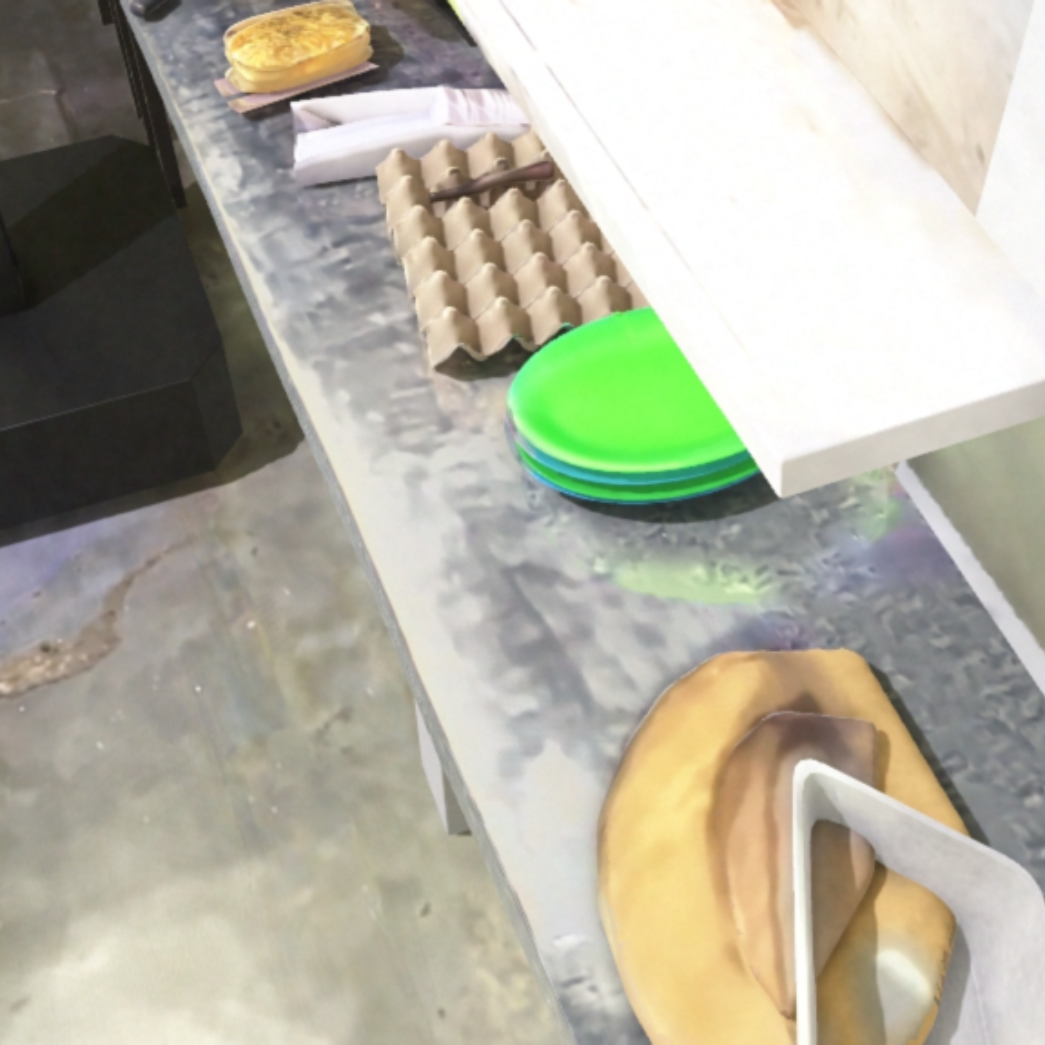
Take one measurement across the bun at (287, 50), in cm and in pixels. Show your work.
True size ≈ 16.8 cm
Edge pixels: (227, 71), (368, 24)
Size in the image = √((368 − 227)² + (71 − 24)²) = 149 px
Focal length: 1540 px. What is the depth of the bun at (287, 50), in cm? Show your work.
Depth = focal length × true size / size in the image = 1540 × 16.8 / 149 = 173.6 cm
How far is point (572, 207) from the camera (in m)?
1.55
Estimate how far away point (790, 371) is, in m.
1.04
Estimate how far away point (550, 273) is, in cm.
148.1
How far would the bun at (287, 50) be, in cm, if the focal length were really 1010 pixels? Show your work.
Depth = focal length × true size / size in the image = 1010 × 16.8 / 149 = 113.9 cm
